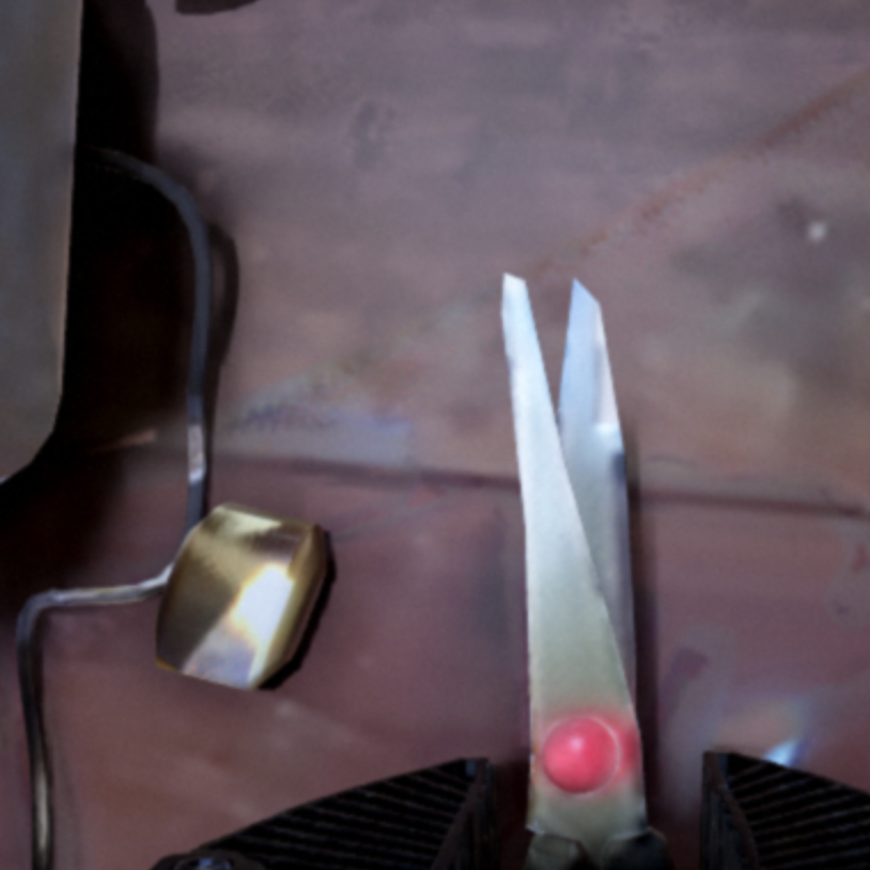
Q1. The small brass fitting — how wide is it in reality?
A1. 2.6 centimetres

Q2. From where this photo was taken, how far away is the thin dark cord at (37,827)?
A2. 22.4 centimetres

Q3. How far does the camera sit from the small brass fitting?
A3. 21.0 centimetres

